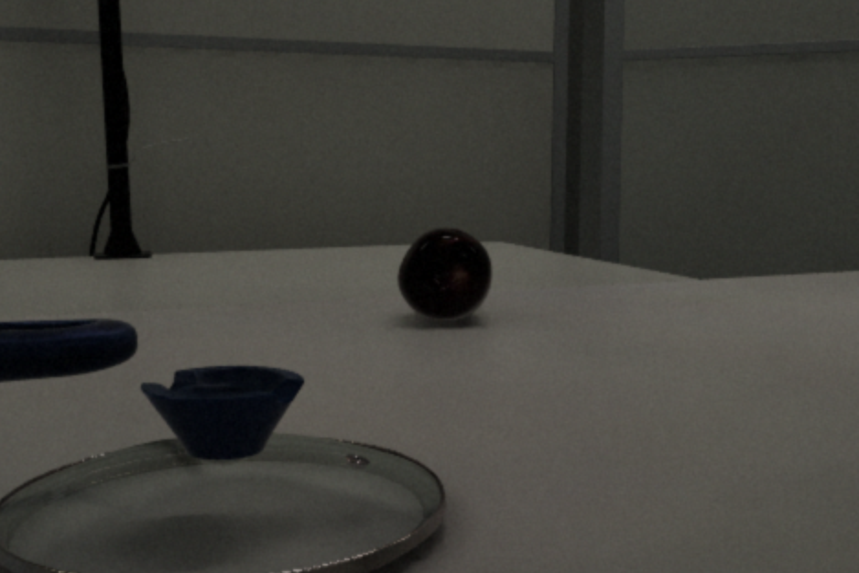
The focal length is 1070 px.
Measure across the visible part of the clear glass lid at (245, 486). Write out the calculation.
Actual size ≈ 16.5 cm
Endpoints: (20, 486), (442, 486)
Size in pixels = 442 − 20 = 422 px
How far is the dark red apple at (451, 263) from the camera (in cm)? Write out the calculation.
Actual size ≈ 7.5 cm
Endpoints: (426, 316), (466, 234)
Size in pixels = √((466 − 426)² + (316 − 234)²) = 91 px
Distance = focal length × actual size ÷ size in pixels = 1070 × 7.5 ÷ 91 = 88.2 cm
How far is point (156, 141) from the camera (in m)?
1.56
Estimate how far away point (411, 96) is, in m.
1.71
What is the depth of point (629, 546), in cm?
39.0
